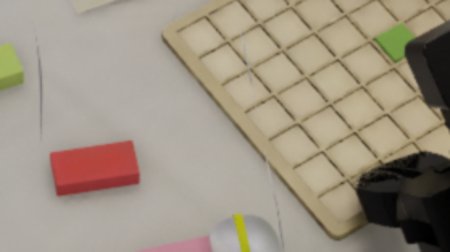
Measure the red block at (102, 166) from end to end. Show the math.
Physical size ≈ 6.0 cm
Edges: (53, 174), (136, 161)
Size in pixels = √((136 − 53)² + (174 − 161)²) = 84 px
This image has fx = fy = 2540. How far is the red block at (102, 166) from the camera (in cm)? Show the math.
Distance = focal length × physical size / size in pixels = 2540 × 6.0 / 84 = 181.4 cm
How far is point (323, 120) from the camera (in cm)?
182.7
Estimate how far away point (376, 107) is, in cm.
183.2
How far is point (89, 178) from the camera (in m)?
1.788
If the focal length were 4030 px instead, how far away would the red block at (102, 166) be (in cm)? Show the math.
Distance = focal length × physical size / size in pixels = 4030 × 6.0 / 84 = 287.9 cm
